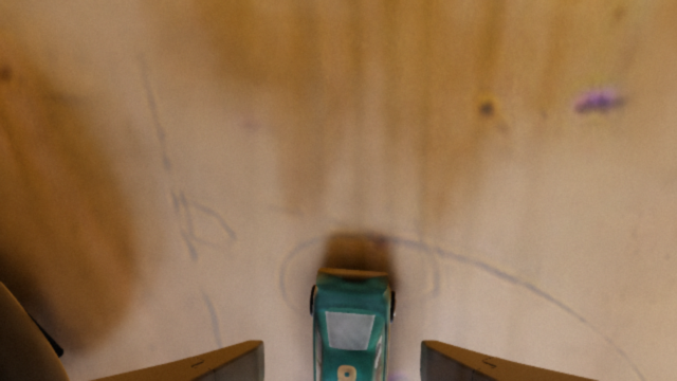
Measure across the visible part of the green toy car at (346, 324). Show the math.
Actual size ~ 2.3 cm
Opposite edges: (312, 324), (390, 324)
Apparent size = 390 - 312 = 78 px
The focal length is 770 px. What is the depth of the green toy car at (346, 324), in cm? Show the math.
Depth = focal length * actual size / apparent size = 770 * 2.3 / 78 = 22.7 cm
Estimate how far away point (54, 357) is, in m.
0.244
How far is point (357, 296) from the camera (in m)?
0.219
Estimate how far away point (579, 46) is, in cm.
18.5
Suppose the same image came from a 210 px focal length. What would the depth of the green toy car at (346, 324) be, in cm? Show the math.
Depth = focal length * actual size / apparent size = 210 * 2.3 / 78 = 6.2 cm
